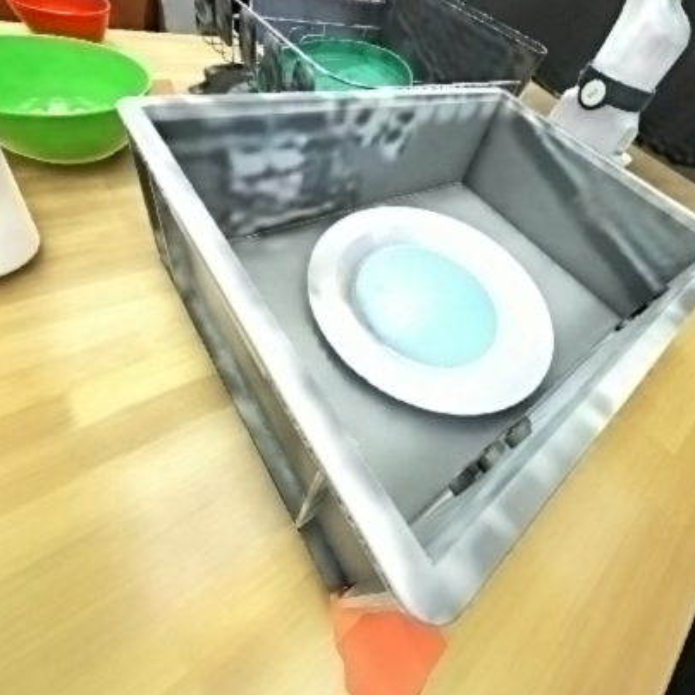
Q1. How much distance separates the camera from the spot at (444,465)?
A1. Along the camera's viewing axis, the spot at (444,465) is 26.7 cm out.

Q2. The plate @ (422,334) and the grey dish rack @ (307,14): distance?
A2. The distance separating the plate @ (422,334) and the grey dish rack @ (307,14) is roughly 53.6 cm.

Q3. Please determine whether the spot at (332,386) is closer to the camera than the light green bowl @ (38,62). (Y/N)
A3. Y.

Q4. Figure out whether the spot at (312,403) or the grey dish rack @ (307,14) is nearer the camera.
A4. Of the two, the grey dish rack @ (307,14) and the spot at (312,403), the one nearest the camera is the spot at (312,403).

Q5. Is the spot at (186,167) less than 10 cm out from the lens? (Y/N)
A5. N.

Q6. How far away from the viewer does the plate @ (422,334) sit?
A6. From the lens, the plate @ (422,334) is about 31.4 cm away.

Q7. Please report the distance between the lens and the spot at (461,374).
A7. From the lens, the spot at (461,374) is about 29.8 cm away.

Q8. the spot at (327,312) further than 10 cm from cam
(Y/N)
A8. Y.

